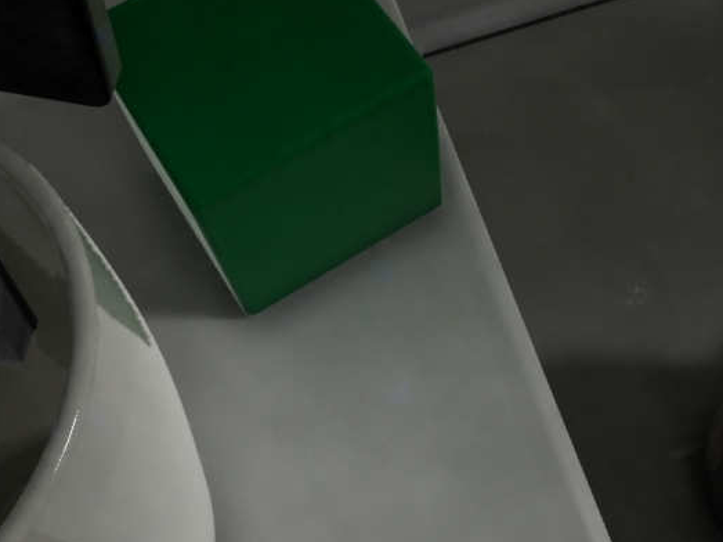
Compare the depth of the green cube at [214, 98] and point [461, 6]. Which is farther?
Answer:
point [461, 6]
Compare the depth of point [589, 147] and point [514, 487]. Which is farther?
Answer:
point [589, 147]
Compare the depth of point [31, 198] and point [220, 491]. Which is farther?
Answer:
point [220, 491]
Compare the depth of point [397, 465] and point [693, 398]. Which is farther?
Answer:
point [693, 398]
Based on this photo, what's the distance between the green cube at [214, 98] and point [461, 6], in centimeters?
Answer:
31.8
How much is the distance from point [220, 491] to point [514, 487], in centimeters?
Answer:
5.8
Point [589, 147] and point [397, 465]: distance, in centimeters?
Answer:
28.6
